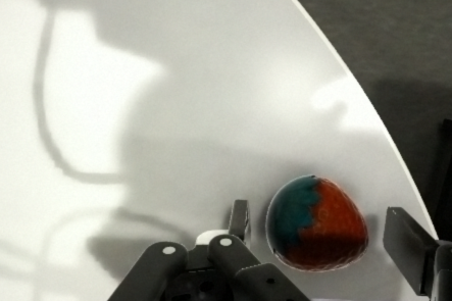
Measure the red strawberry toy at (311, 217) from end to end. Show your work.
Real span ≈ 4.2 cm
Edges: (298, 177), (329, 270)
Apparent span = sqrt((329 - 298)^2 + (270 - 177)^2) = 98 px
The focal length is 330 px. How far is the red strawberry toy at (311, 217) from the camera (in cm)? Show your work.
Depth = focal length * real span / apparent span = 330 * 4.2 / 98 = 14.1 cm
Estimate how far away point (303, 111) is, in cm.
16.6
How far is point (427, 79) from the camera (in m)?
0.901
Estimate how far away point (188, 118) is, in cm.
16.7
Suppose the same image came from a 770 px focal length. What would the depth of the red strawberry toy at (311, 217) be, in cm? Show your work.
Depth = focal length * real span / apparent span = 770 * 4.2 / 98 = 33.0 cm
